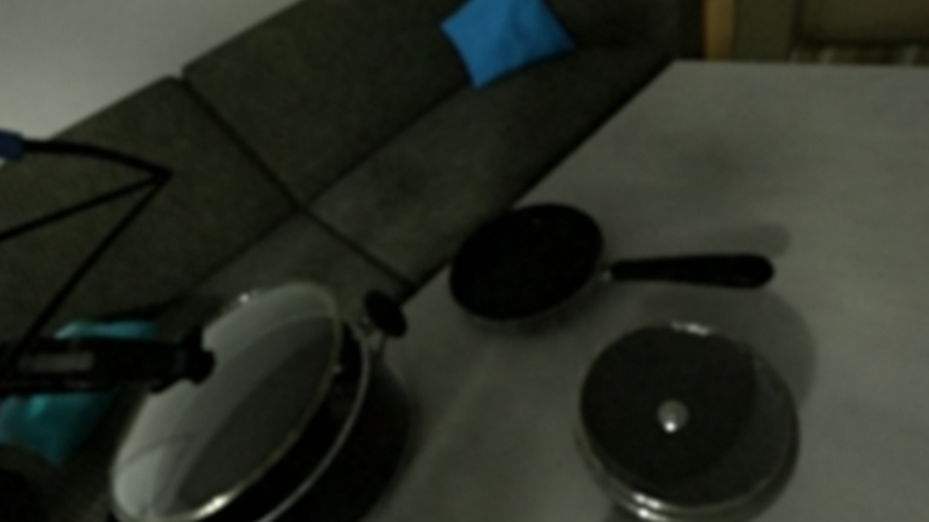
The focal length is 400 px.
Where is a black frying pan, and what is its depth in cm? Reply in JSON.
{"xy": [543, 284], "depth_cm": 50.4}
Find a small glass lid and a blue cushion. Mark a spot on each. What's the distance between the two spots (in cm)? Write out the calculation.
Small glass lid: at (657, 453), depth ~ 27.8 cm
Blue cushion: at (511, 25), depth ~ 102.1 cm
Difference in the image plane ~ 78.7 cm
Depth difference = 102.1 - 27.8 = 74.3 cm
Straight-line distance = sqrt(difference in the image plane**2 + depth difference**2) = sqrt(78.7**2 + 74.3**2) = 108.2 cm
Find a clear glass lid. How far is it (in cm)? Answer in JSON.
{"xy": [264, 352], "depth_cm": 33.4}
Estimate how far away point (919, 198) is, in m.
0.412
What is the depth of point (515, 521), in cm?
34.2
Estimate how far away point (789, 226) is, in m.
0.442
